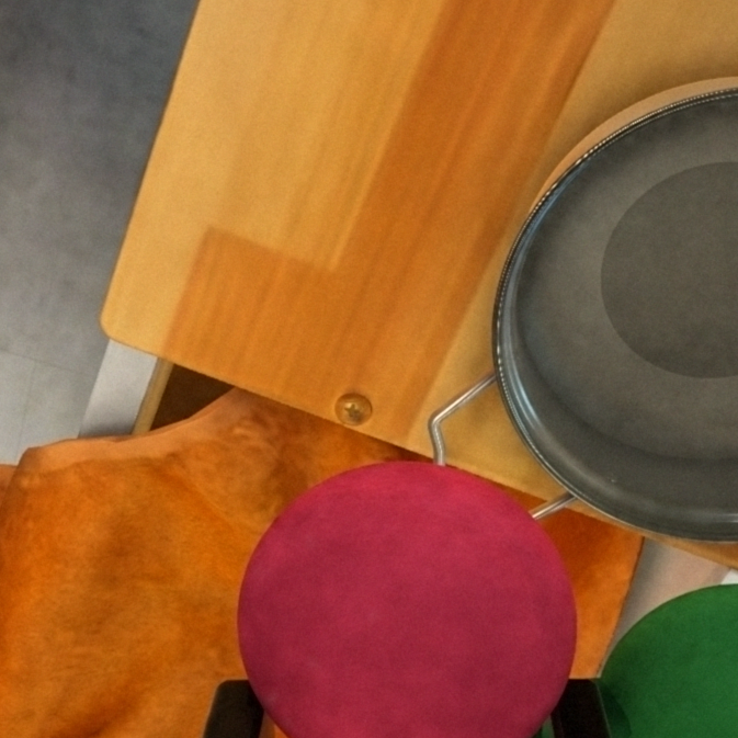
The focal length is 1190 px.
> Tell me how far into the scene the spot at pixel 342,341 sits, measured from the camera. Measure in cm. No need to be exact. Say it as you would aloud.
twenty-seven centimetres
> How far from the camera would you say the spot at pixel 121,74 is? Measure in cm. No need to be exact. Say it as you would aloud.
eighty-four centimetres
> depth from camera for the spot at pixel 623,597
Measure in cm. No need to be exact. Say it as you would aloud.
thirty-four centimetres
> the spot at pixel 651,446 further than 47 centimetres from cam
no
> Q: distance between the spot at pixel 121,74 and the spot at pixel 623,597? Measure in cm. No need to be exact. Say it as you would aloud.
sixty-two centimetres
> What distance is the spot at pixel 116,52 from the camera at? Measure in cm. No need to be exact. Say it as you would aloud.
eighty-three centimetres
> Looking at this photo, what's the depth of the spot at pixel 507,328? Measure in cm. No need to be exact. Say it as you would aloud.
twenty-four centimetres
